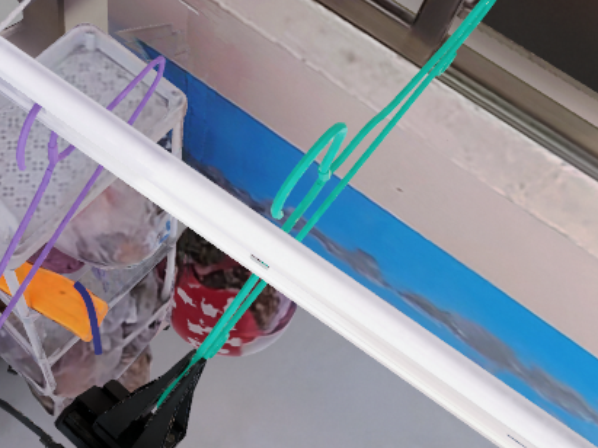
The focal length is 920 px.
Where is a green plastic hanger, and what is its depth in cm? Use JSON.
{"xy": [325, 175], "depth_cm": 56.7}
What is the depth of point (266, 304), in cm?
205.3
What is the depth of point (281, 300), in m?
2.03
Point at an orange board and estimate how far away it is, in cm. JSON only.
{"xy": [70, 306], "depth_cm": 137.6}
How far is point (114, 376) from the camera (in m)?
1.75
